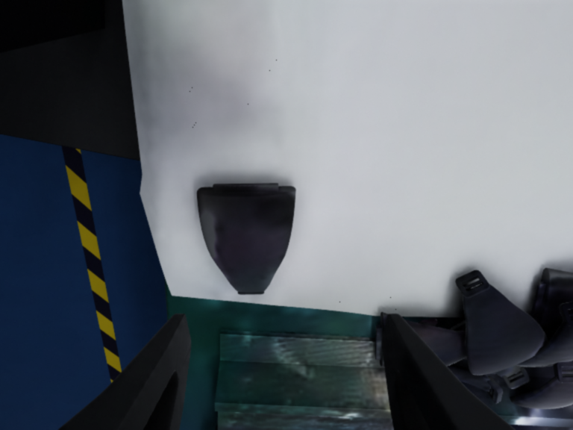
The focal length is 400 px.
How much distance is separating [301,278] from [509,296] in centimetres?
11.4

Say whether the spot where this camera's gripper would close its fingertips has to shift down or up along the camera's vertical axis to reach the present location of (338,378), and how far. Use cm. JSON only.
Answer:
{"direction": "down", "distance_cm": 6.3}

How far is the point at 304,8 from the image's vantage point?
144 mm

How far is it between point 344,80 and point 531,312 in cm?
16.3

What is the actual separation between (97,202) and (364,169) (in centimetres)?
108.1

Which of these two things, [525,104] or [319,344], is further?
[319,344]

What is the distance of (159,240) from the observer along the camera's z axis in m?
0.20

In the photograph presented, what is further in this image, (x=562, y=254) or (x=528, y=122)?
(x=562, y=254)

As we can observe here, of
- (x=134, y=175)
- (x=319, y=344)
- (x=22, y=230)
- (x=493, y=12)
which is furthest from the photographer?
(x=22, y=230)

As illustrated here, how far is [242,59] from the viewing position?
153 millimetres

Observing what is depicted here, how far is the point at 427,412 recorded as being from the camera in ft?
0.27

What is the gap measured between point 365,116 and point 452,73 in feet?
0.12

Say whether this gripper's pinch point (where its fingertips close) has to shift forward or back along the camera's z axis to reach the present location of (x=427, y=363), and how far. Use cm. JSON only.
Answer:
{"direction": "back", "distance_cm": 2.8}

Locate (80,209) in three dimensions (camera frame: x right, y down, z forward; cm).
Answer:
(-57.6, -1.6, 110.7)

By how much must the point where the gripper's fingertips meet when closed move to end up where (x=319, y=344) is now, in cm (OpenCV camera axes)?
(1.9, 4.2, 11.3)

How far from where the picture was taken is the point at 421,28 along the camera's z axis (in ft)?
0.48

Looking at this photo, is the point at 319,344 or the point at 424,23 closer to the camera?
the point at 424,23

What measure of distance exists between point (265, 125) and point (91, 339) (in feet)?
4.75

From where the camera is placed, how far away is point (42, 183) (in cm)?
106.9

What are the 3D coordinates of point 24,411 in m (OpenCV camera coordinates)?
(-1.032, 0.776, 1.560)

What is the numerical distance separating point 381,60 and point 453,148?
0.05 m

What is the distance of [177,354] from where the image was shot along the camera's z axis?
0.10 metres

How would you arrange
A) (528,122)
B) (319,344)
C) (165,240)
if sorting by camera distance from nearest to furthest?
(528,122), (165,240), (319,344)

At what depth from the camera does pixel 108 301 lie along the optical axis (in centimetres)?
127.8

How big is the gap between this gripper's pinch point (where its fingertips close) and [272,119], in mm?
88

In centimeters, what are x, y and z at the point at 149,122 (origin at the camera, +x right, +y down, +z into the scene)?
(-5.8, -3.9, 16.6)

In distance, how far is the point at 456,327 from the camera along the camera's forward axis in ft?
0.70
